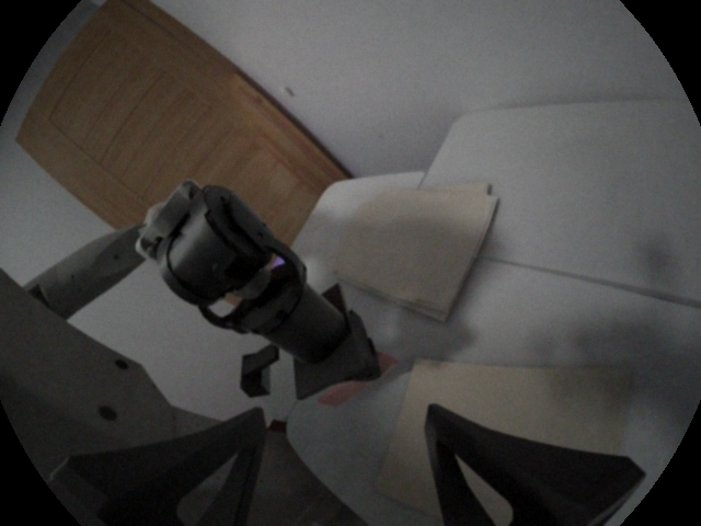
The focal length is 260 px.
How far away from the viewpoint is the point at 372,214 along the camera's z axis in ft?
1.73

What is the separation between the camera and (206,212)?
0.403 ft

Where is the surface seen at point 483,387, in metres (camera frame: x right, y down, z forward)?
(0.141, 0.131, 0.227)

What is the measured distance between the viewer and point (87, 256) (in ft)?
1.05

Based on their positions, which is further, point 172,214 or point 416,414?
point 416,414

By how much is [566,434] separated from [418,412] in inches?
6.67

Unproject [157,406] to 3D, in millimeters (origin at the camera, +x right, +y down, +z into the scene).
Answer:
(-302, 223, 281)

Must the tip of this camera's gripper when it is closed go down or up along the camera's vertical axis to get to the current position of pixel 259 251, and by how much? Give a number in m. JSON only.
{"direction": "up", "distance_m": 0.069}

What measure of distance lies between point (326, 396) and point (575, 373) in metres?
0.28

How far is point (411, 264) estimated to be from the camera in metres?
0.38

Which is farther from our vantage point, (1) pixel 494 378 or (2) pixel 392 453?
(2) pixel 392 453

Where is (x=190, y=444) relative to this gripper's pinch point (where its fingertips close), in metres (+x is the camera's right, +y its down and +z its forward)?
(-0.038, -0.017, -0.043)

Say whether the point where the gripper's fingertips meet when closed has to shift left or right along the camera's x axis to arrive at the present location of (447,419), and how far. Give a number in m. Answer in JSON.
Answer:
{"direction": "right", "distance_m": 0.032}

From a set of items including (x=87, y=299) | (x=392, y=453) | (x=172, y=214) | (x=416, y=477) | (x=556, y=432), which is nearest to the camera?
(x=172, y=214)

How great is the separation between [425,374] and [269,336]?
0.653ft

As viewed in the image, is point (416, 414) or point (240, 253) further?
point (416, 414)

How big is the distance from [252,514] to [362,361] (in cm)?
39.4

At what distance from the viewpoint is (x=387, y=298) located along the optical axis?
38.8cm

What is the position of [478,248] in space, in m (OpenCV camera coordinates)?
(0.168, -0.020, 0.313)

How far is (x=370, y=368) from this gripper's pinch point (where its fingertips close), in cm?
11.3

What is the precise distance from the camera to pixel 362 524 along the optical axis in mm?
433

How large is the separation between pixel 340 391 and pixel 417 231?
0.886 ft

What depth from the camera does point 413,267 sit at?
0.38 meters

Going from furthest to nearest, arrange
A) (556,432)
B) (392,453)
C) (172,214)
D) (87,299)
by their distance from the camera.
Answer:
(87,299)
(392,453)
(556,432)
(172,214)

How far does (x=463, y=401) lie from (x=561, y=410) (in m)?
0.11

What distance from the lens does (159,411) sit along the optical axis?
27.8 centimetres

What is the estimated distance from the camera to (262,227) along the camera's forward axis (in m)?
0.16
